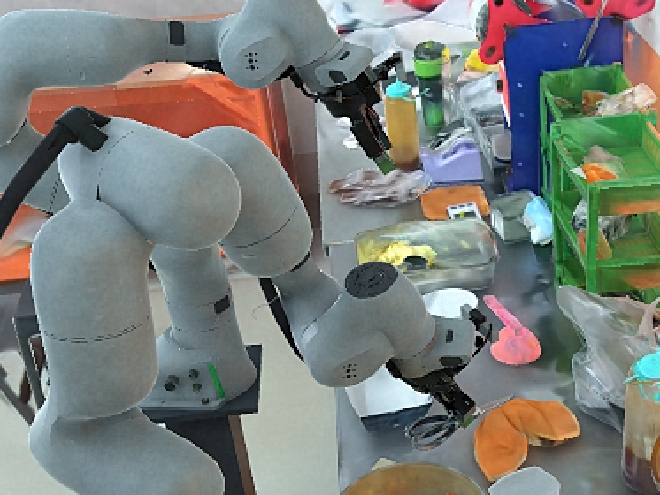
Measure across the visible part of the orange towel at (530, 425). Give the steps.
True span ≈ 17.9 cm
Edge pixels: (476, 455), (566, 406)
Span in pixels = sqrt((566 - 476)^2 + (455 - 406)^2) = 102 px
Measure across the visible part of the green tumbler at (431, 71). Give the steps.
True span ≈ 23.4 cm
Edge pixels: (431, 41), (431, 126)
Span in pixels = 126 - 41 = 85 px
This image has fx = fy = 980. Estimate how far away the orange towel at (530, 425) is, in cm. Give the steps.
Depth = focal length * true span / span in pixels = 980 * 17.9 / 102 = 172.0 cm
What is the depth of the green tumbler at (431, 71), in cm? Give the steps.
Depth = focal length * true span / span in pixels = 980 * 23.4 / 85 = 269.8 cm
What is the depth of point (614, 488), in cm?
154.4
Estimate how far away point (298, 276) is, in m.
1.311
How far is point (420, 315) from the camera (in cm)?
130.5
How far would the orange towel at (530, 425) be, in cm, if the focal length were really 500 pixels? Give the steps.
Depth = focal length * true span / span in pixels = 500 * 17.9 / 102 = 87.7 cm
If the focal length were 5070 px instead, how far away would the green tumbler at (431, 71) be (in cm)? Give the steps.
Depth = focal length * true span / span in pixels = 5070 * 23.4 / 85 = 1395.7 cm
